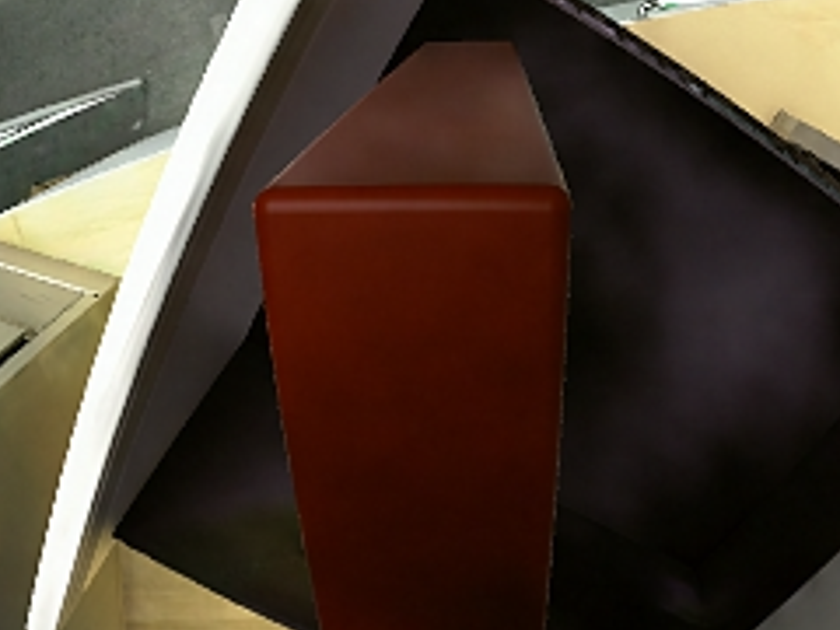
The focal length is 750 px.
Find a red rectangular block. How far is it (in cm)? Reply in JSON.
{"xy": [439, 320], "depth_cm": 9.4}
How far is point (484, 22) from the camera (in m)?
0.435
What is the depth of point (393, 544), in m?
0.110
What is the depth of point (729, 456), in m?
0.555
